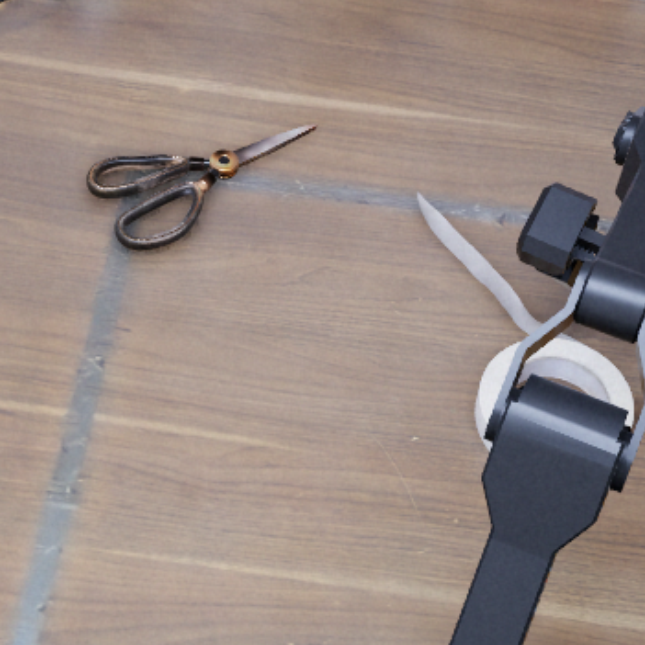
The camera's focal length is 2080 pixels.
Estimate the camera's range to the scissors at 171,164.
1.69 m
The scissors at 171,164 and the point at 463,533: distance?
0.40 m
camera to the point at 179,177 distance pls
1.68 m
